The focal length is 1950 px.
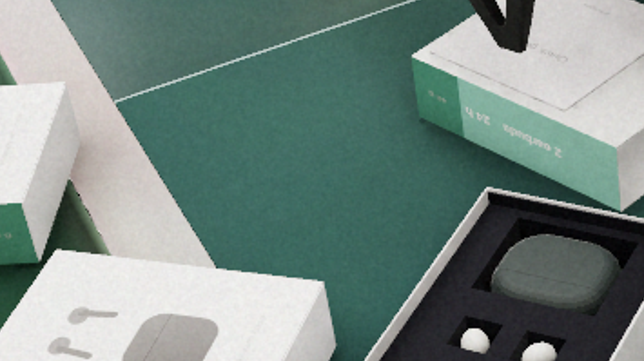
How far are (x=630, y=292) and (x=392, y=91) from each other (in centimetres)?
22.5

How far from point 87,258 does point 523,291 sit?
0.189 m

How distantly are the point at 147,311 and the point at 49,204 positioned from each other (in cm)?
13.5

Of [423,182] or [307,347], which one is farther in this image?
[423,182]

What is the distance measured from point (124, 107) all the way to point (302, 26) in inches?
4.31

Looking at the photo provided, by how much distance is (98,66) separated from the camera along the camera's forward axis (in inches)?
40.97

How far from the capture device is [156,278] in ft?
2.717

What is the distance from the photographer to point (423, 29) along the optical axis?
1024mm

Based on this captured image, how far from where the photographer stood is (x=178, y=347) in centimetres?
79.1

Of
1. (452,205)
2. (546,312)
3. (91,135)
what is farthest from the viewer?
(91,135)

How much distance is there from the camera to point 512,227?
0.842m

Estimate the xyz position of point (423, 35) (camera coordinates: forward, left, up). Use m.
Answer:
(1.020, -0.053, 0.076)

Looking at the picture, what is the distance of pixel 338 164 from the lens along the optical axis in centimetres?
93.9

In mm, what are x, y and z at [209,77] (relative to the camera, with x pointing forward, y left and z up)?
(1017, 59, 54)

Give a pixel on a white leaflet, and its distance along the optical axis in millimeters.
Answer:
(566, 28), 936 millimeters

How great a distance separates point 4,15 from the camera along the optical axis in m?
1.098

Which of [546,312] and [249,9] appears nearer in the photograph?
[546,312]

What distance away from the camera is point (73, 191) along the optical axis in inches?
37.60
